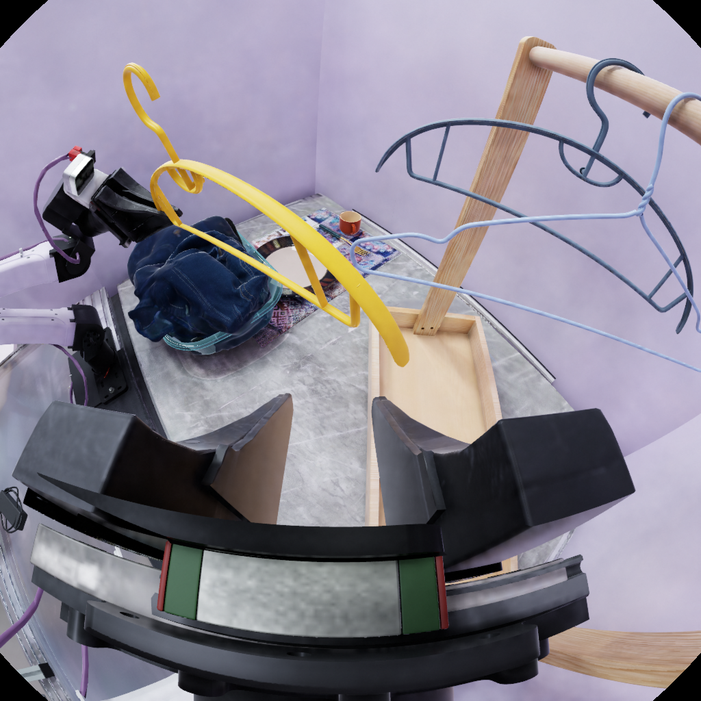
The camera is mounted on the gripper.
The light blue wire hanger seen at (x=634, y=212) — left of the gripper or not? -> no
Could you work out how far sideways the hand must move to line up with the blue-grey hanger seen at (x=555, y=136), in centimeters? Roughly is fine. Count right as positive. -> 18
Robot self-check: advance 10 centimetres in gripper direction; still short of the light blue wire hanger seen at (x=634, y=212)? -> no
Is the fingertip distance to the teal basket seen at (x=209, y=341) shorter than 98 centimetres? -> yes
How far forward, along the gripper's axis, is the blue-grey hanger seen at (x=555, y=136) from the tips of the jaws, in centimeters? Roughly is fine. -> 17
